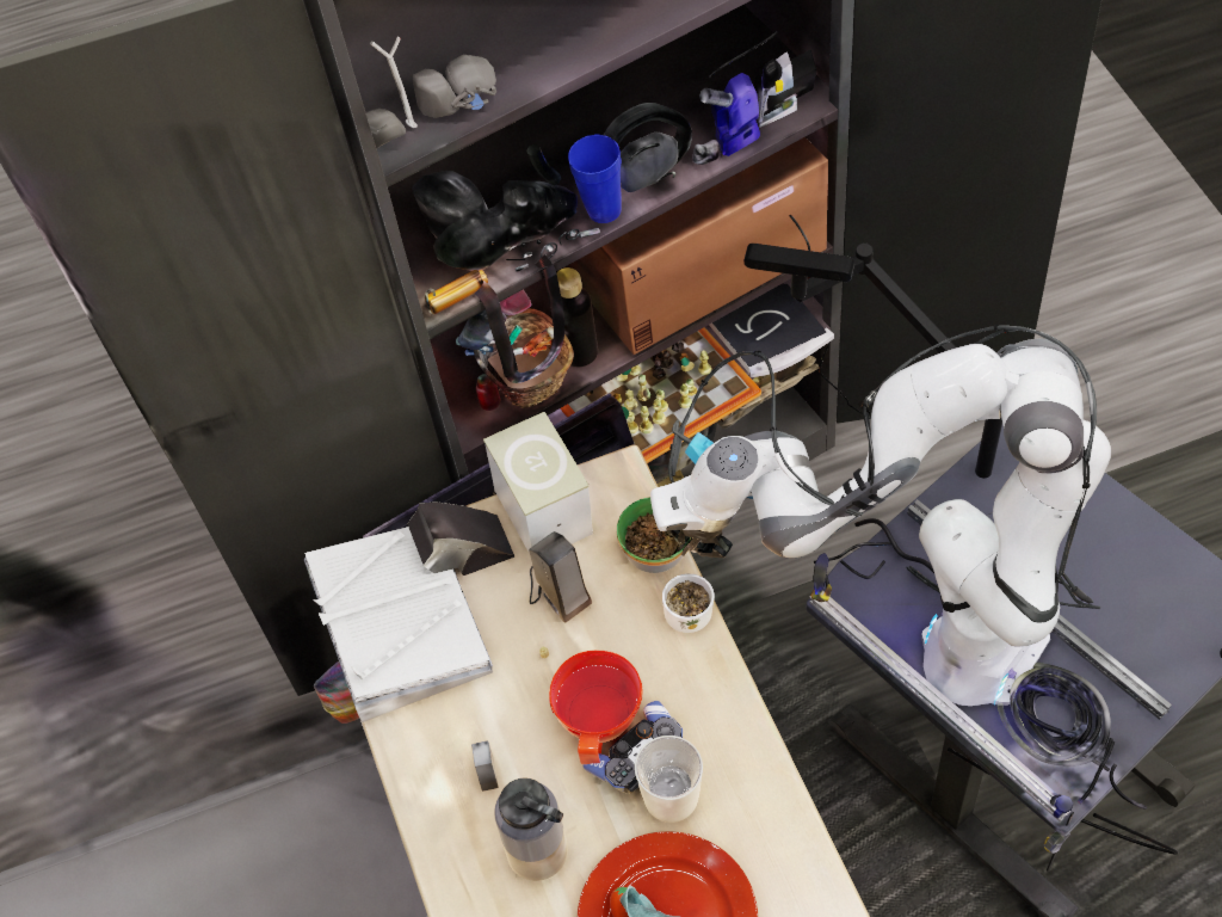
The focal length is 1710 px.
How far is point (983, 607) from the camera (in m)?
2.514
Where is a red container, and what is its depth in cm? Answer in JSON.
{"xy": [587, 690], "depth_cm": 261.4}
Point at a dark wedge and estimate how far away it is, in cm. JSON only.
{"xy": [452, 536], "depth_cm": 268.7}
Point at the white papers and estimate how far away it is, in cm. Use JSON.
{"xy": [430, 651], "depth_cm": 265.8}
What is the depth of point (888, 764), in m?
3.576
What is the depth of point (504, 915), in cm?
247.3
